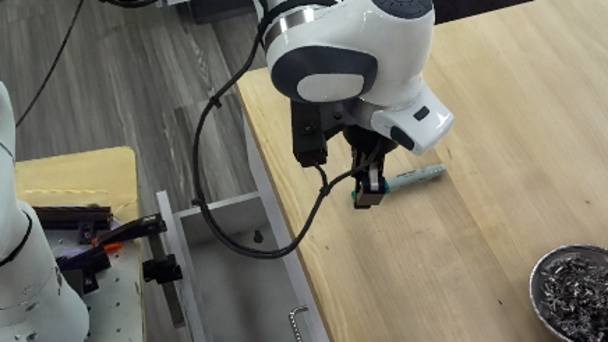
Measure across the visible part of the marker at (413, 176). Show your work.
Actual span ≈ 8.6 cm
Opposite edges: (388, 185), (444, 166)
Apparent span = √((444 - 388)² + (185 - 166)²) = 59 px
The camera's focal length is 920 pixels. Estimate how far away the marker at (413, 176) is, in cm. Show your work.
Depth = focal length × actual span / apparent span = 920 × 8.6 / 59 = 134.1 cm
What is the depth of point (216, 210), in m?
1.558
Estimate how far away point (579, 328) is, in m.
1.073
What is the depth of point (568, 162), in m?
1.285
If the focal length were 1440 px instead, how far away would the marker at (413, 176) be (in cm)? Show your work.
Depth = focal length × actual span / apparent span = 1440 × 8.6 / 59 = 209.9 cm
